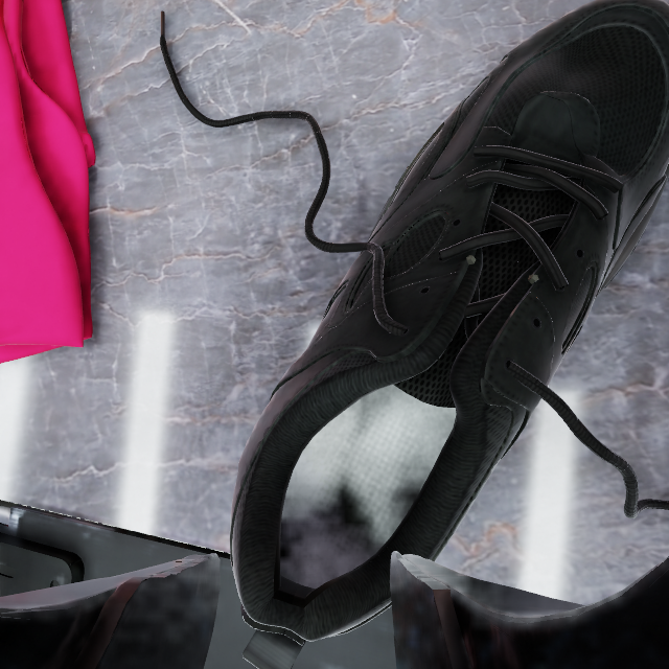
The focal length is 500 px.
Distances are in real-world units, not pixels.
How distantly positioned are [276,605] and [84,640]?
10.0cm

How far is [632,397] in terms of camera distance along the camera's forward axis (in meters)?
0.228

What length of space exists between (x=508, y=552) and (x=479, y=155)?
0.591 ft

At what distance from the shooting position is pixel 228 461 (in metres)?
0.271

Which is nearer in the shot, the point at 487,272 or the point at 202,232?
the point at 487,272

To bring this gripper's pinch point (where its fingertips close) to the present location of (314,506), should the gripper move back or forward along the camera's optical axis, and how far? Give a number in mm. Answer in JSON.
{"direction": "forward", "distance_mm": 105}

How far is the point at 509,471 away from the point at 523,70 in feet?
0.576

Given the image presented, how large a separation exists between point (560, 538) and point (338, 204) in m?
0.198

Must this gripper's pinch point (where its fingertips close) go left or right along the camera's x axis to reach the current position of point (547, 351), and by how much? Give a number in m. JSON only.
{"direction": "right", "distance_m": 0.070}

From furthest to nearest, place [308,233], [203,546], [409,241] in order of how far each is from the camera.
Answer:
[203,546]
[308,233]
[409,241]

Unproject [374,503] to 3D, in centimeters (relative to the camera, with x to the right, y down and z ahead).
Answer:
(1.7, 7.1, 20.8)

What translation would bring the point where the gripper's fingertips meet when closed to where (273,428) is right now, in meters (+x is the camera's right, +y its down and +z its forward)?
(-0.016, -0.012, 0.067)

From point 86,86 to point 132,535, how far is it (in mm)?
273

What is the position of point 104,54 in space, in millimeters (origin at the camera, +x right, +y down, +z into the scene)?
(-143, -173, 308)

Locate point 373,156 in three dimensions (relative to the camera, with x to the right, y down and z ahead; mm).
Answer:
(21, -95, 264)

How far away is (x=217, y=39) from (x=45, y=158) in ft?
0.404

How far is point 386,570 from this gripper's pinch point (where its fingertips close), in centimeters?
6.5

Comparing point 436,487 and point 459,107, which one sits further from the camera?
point 459,107

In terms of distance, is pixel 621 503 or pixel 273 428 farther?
pixel 621 503

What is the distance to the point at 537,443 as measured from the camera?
9.30 inches

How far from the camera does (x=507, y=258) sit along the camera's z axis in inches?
6.84

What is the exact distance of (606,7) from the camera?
19.0cm

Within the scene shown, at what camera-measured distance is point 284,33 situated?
11.06 inches

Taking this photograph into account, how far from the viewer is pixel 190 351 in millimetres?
281

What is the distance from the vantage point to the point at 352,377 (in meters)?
0.159

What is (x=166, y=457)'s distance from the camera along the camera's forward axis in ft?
0.917

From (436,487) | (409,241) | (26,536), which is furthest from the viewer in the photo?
(26,536)
